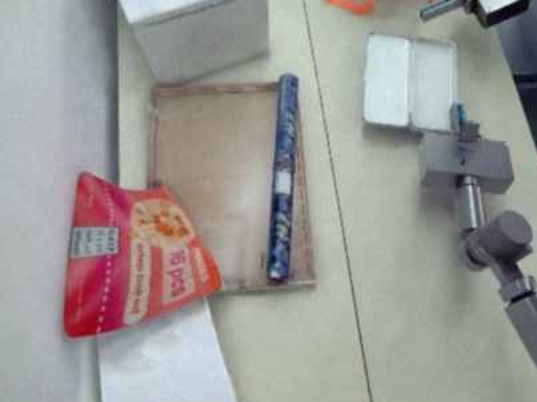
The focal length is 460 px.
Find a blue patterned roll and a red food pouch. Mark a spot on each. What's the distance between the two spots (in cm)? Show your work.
Blue patterned roll: pixel (275, 270), depth ≈ 74.0 cm
Red food pouch: pixel (128, 254), depth ≈ 68.3 cm
Difference across the image ≈ 21.4 cm
Depth difference = 74.0 − 68.3 = 5.7 cm
Total distance = √(difference across the image² + depth difference²) = √(21.4² + 5.7²) = 22.1 cm
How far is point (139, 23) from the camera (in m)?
0.735
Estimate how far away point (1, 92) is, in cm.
52.8
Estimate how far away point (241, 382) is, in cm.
73.6
